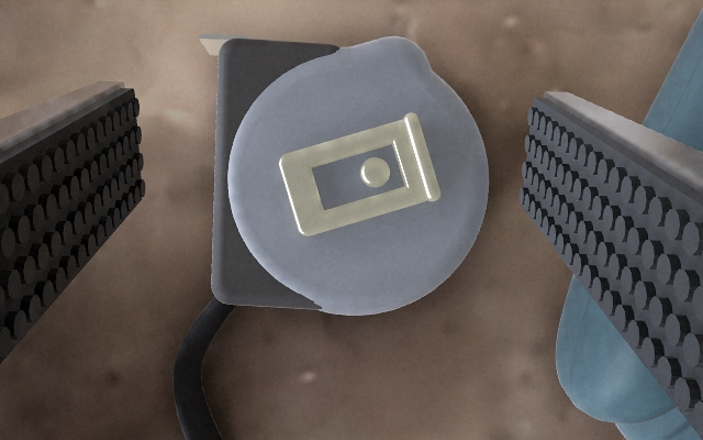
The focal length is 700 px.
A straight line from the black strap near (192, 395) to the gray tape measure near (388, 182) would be 7 cm long.
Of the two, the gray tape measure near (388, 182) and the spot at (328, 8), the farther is the spot at (328, 8).
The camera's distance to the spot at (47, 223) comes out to 9 cm.
